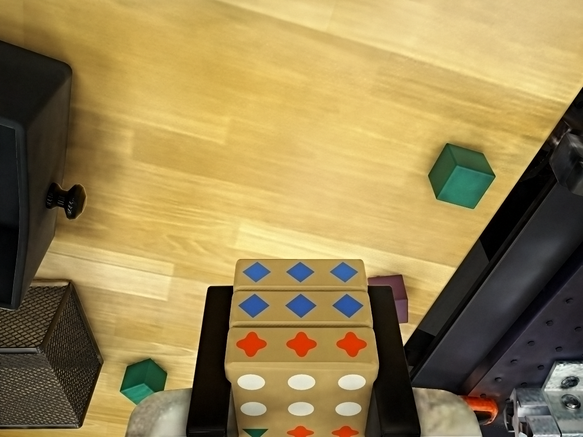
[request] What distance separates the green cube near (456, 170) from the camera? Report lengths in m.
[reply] 0.295
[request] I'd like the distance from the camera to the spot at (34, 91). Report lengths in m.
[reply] 0.249
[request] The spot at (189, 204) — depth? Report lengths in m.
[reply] 0.342
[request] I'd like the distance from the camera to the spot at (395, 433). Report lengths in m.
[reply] 0.095
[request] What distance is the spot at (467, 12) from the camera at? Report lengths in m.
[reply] 0.266
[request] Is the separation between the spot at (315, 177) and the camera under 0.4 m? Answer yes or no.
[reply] Yes
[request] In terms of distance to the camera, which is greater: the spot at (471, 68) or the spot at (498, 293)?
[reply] spot at (498, 293)
